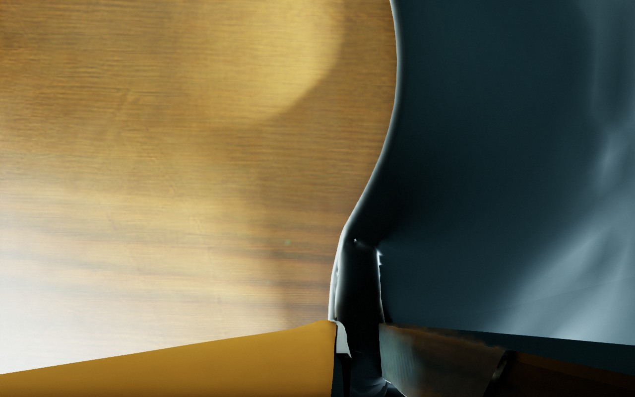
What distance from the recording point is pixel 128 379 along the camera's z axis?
0.02m

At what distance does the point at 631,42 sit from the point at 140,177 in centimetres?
14.5

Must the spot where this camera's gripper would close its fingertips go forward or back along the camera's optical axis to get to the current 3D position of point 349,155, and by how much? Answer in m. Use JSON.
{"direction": "forward", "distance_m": 0.045}

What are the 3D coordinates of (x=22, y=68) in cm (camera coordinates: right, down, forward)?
(-9.8, -4.3, 12.8)

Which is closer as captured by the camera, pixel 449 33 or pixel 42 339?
pixel 449 33

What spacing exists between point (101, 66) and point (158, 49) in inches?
0.79

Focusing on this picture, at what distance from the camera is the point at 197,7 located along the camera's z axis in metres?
0.13

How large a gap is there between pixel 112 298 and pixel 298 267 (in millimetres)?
68

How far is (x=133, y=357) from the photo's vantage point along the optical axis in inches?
1.07

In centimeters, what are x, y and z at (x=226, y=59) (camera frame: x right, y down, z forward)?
(-3.0, -4.6, 12.8)

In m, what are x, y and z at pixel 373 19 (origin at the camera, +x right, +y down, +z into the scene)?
(0.018, -0.059, 0.127)

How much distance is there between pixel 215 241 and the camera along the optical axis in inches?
5.38

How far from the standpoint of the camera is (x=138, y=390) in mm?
18

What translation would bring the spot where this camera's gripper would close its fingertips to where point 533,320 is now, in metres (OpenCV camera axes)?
(0.046, -0.004, 0.008)

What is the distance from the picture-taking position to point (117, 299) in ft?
0.46

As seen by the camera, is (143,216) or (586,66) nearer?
(586,66)

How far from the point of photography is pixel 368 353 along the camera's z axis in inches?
2.87

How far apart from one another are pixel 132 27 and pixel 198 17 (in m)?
0.02

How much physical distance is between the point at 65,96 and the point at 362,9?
10.3 cm

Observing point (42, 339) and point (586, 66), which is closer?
point (586, 66)

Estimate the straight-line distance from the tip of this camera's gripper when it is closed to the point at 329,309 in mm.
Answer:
11

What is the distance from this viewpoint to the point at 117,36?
127 millimetres

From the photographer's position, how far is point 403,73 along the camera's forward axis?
0.10 m

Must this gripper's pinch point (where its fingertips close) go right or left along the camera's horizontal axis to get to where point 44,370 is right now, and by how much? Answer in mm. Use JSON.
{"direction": "left", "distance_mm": 24}
